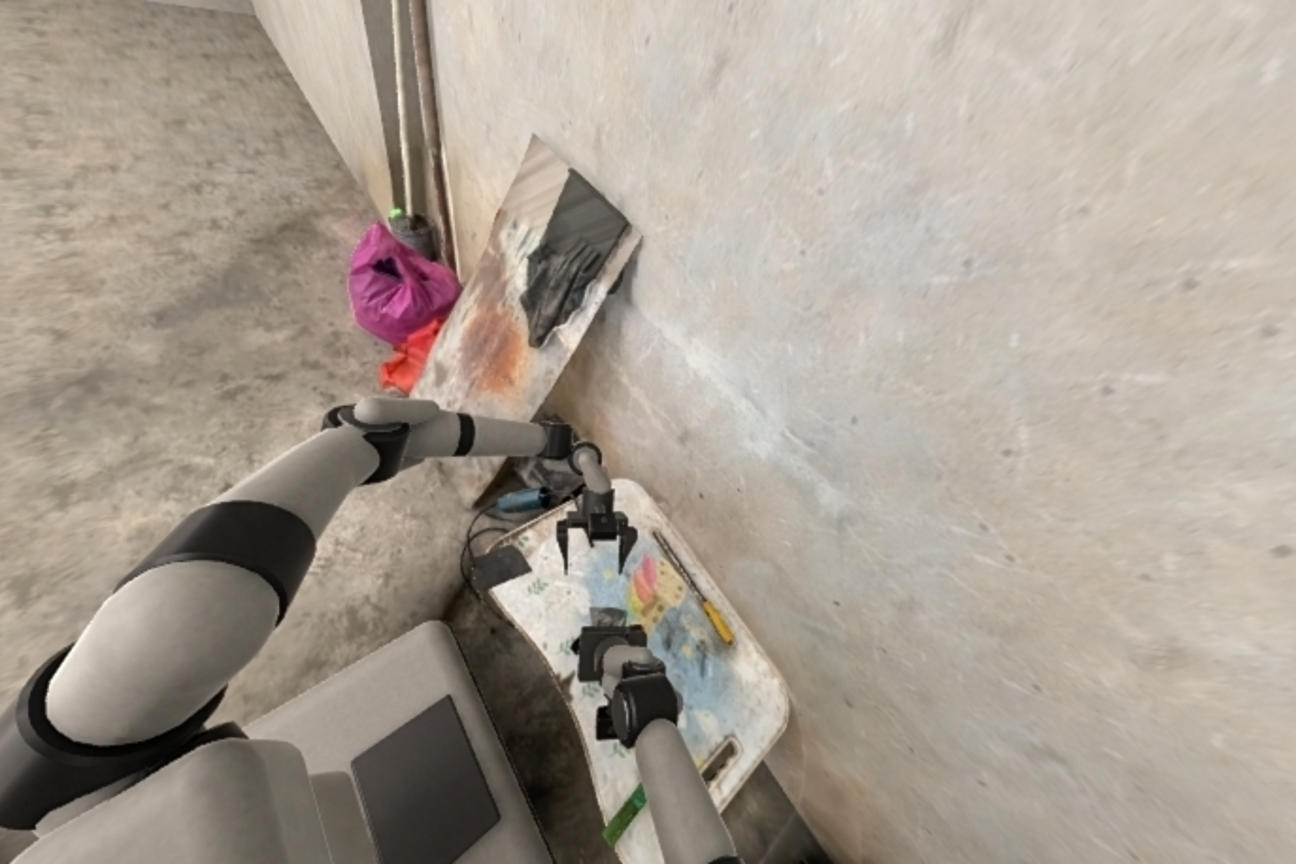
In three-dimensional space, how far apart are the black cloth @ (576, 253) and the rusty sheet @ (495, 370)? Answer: 364 mm
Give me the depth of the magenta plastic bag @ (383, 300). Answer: 1212 mm
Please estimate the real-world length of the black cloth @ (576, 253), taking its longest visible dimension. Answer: 339 mm
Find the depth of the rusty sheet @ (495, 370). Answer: 1001 mm
